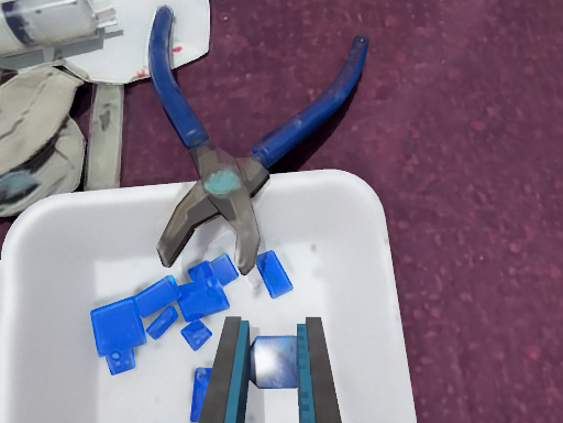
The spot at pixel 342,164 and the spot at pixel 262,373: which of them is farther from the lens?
The spot at pixel 342,164.
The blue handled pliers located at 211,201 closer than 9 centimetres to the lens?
No.
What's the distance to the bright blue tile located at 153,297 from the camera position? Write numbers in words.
Fourteen centimetres.
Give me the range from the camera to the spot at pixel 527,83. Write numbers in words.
Seventeen centimetres.
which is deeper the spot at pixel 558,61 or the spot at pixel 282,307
The spot at pixel 558,61.
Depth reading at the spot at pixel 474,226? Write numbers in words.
Sixteen centimetres.
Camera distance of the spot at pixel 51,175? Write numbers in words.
Sixteen centimetres.
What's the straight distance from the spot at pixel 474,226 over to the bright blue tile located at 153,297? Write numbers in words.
Fifteen centimetres.
